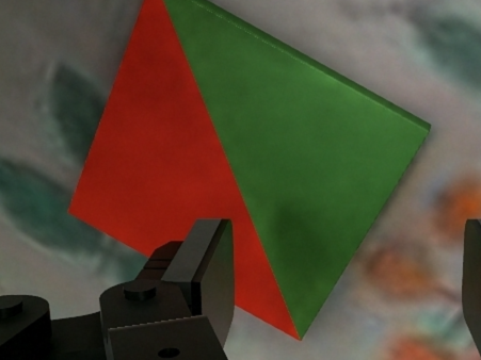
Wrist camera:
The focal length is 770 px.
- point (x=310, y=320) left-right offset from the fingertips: 1 cm left
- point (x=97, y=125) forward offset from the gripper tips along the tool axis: 5 cm
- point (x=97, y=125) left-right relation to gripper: left
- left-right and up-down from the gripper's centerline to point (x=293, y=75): 1 cm left, 4 cm up
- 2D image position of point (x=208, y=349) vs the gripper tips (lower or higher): lower
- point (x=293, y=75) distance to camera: 17 cm
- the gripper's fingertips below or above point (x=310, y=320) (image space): above
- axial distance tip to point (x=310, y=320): 4 cm
